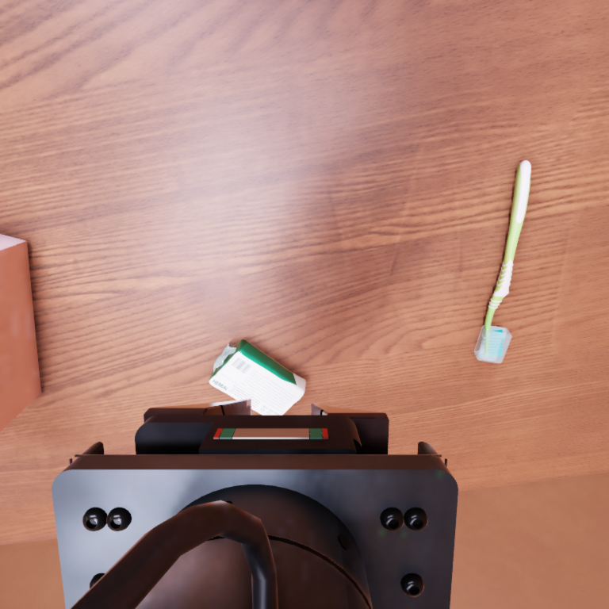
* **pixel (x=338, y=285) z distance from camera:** 31 centimetres.
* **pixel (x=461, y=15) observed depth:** 22 centimetres.
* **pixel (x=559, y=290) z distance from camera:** 32 centimetres.
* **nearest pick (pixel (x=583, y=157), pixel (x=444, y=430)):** Pixel (x=583, y=157).
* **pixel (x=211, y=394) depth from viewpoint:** 37 centimetres.
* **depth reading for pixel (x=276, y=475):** 8 centimetres.
